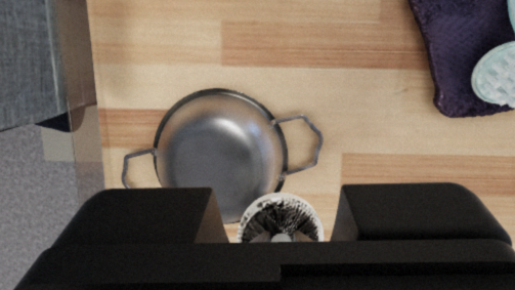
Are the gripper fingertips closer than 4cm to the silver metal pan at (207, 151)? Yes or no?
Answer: no
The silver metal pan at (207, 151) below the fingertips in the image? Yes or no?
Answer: no
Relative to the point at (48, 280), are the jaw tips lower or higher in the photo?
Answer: higher
